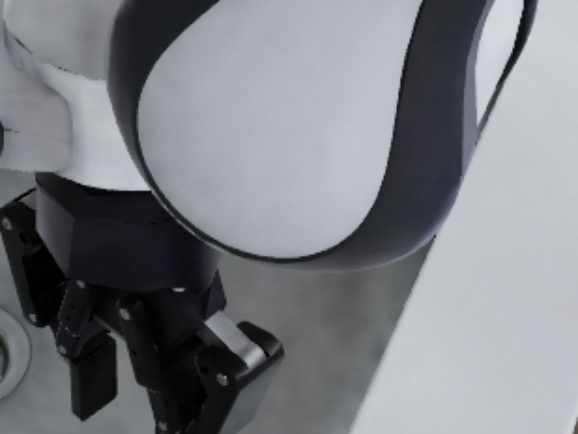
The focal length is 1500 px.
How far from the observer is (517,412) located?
0.734 metres

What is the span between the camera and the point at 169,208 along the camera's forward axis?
39.1 cm

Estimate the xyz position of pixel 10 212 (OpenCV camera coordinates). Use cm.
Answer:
(-11.4, -0.2, 61.8)

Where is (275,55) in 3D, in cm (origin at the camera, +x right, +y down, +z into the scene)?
(-0.3, -3.8, 35.2)

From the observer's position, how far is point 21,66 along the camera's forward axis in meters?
0.500

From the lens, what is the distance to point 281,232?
0.377 m

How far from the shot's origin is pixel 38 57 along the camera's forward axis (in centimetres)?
48.8

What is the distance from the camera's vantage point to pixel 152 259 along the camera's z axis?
0.544 metres

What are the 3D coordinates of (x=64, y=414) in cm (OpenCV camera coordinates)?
(-13.4, 11.8, 90.8)

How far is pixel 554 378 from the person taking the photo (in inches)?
29.69

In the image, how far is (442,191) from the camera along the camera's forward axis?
37.4 cm

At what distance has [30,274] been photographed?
63.4 centimetres
